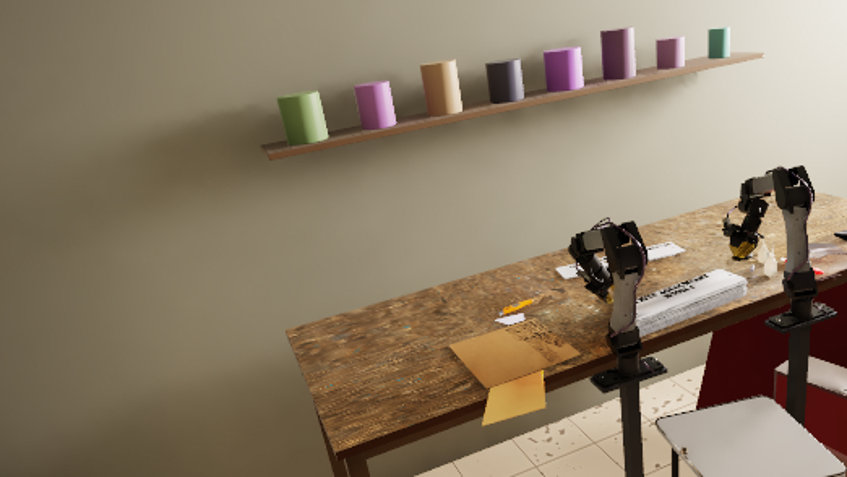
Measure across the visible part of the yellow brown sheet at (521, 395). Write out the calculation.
Physical span ≈ 17.0 cm
Edges: (487, 405), (543, 389)
Apparent span = √((543 - 487)² + (405 - 389)²) = 58 px
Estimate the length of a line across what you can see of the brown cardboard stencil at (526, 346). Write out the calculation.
Physical span ≈ 32.7 cm
Edges: (467, 367), (559, 335)
Apparent span = √((559 - 467)² + (367 - 335)²) = 97 px
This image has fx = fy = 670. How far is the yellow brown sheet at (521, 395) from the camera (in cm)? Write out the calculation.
Distance = focal length · physical span / apparent span = 670 · 17.0 / 58 = 196.4 cm
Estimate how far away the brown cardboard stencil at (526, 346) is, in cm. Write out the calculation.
Distance = focal length · physical span / apparent span = 670 · 32.7 / 97 = 225.9 cm
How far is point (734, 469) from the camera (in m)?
1.851
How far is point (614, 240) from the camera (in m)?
1.736
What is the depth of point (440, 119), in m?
2.482
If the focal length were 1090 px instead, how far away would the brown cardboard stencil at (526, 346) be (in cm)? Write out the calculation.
Distance = focal length · physical span / apparent span = 1090 · 32.7 / 97 = 367.5 cm
